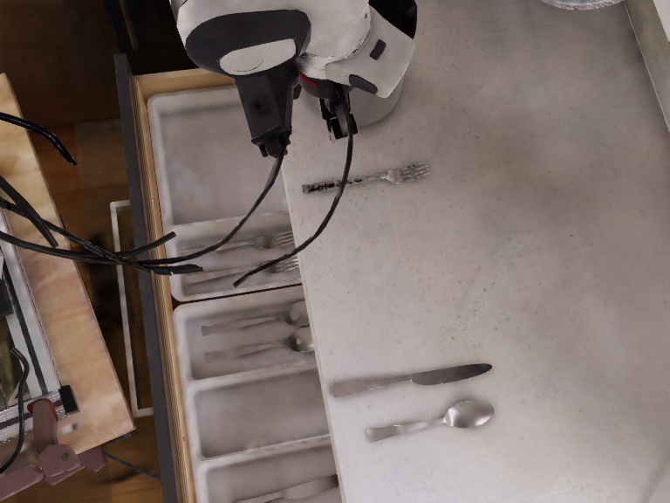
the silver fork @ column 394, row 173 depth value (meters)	1.051
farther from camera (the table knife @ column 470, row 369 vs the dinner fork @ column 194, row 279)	dinner fork
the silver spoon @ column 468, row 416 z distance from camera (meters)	0.955
